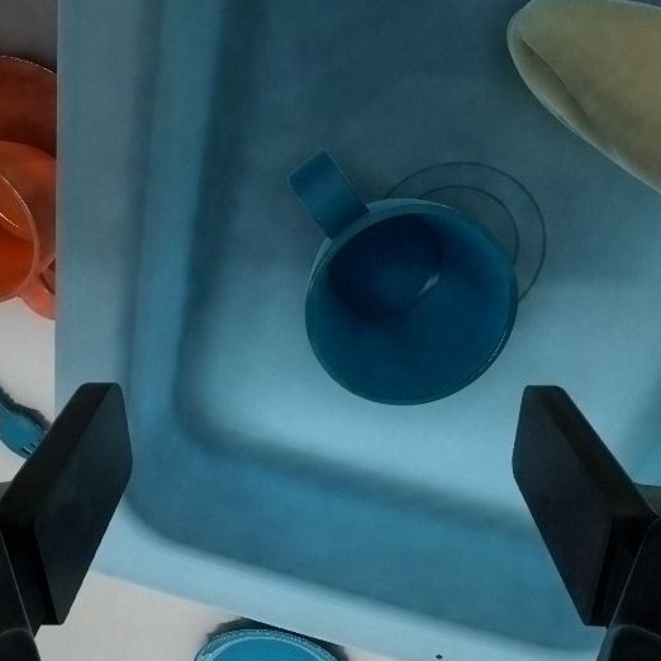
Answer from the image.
Prompt: What's the z-distance of the surface at (286, 338) from the camera?
Response: 21.6 centimeters.

Prompt: What's the z-distance of the blue toy fork at (12, 427) from the camera?
Response: 29.7 centimeters.

Prompt: What's the z-distance of the blue cup at (407, 324) from the camera?
Response: 20.1 centimeters.

Prompt: What's the z-distance of the surface at (184, 127) from the camera?
Response: 15.3 centimeters.

Prompt: What's the z-distance of the surface at (402, 151) from the camera?
Response: 18.1 centimeters.

